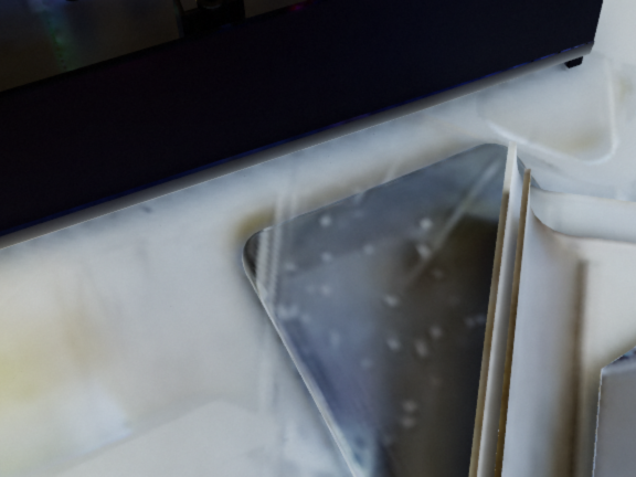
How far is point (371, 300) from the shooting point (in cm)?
27.2

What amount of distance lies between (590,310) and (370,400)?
5.3 cm

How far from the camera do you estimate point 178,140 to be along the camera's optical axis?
277 millimetres

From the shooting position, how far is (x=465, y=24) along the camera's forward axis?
28.5 centimetres

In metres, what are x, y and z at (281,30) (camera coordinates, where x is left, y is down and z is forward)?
(0.009, -0.048, 0.261)

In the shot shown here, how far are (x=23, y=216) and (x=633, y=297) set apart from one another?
5.72 inches

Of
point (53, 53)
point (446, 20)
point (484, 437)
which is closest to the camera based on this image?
point (484, 437)

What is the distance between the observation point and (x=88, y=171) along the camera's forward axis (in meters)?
0.274

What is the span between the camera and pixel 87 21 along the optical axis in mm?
336

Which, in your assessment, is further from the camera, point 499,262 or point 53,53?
point 53,53

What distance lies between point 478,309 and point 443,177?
41mm

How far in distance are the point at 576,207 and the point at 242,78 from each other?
8.5 cm

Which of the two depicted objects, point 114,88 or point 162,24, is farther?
point 162,24

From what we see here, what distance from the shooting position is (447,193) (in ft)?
0.952

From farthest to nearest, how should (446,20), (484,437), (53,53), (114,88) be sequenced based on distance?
(53,53) > (446,20) > (114,88) > (484,437)

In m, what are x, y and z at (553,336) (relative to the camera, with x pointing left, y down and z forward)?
(-0.051, 0.021, 0.243)

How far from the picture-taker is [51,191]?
274 millimetres

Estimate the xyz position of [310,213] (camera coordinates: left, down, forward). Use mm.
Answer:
(2, -6, 288)

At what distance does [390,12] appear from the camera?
0.888ft

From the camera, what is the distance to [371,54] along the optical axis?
0.280 m

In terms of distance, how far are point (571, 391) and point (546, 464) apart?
1.8cm

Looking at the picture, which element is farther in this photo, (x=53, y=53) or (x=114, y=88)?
(x=53, y=53)

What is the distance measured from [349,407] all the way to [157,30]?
0.137 metres
